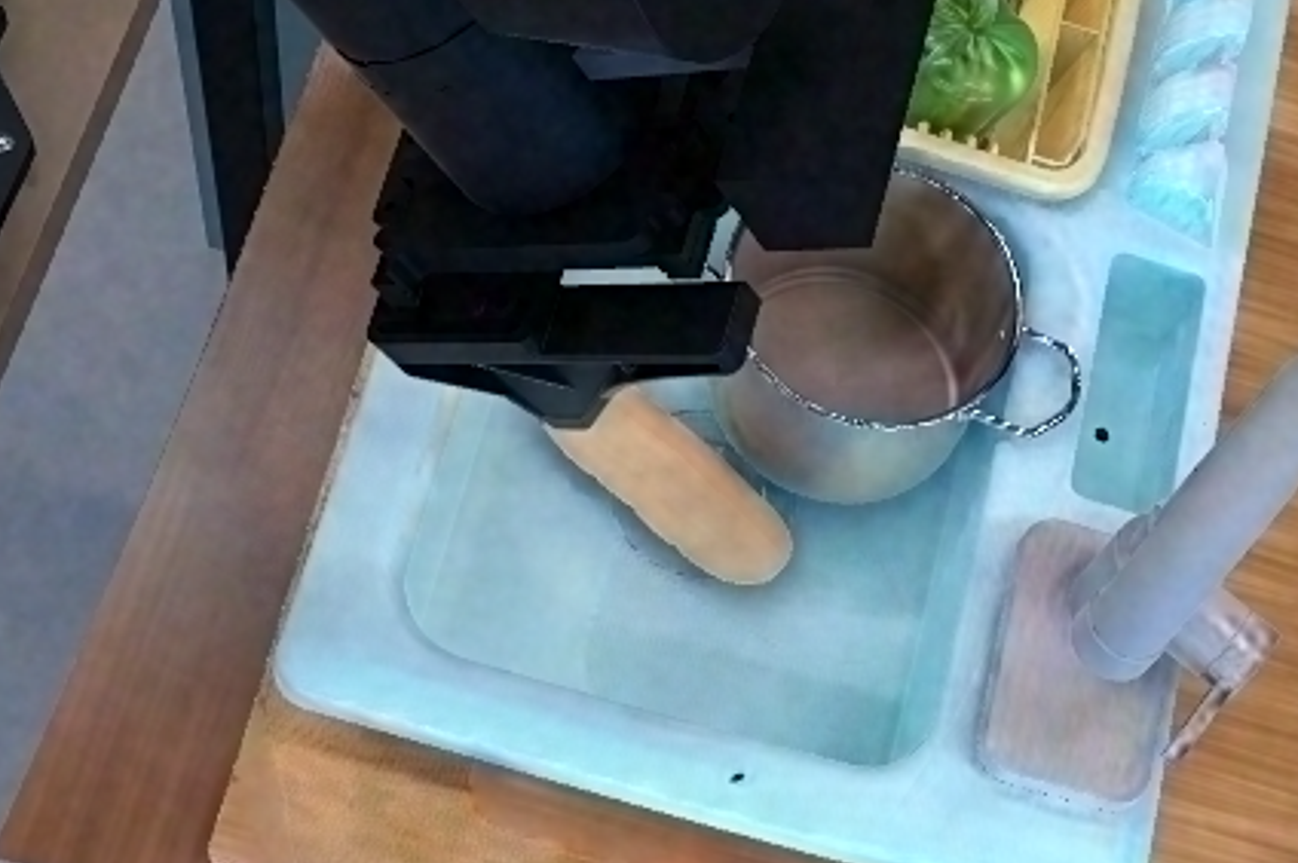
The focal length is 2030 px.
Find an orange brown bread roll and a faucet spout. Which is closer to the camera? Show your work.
Orange brown bread roll: at (668, 491), depth ≈ 65.0 cm
Faucet spout: at (1149, 555), depth ≈ 44.7 cm
Compare the depths: 44.7 < 65.0
Closer to the camera: faucet spout
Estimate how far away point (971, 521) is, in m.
0.640
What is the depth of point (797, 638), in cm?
66.7
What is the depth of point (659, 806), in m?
0.587
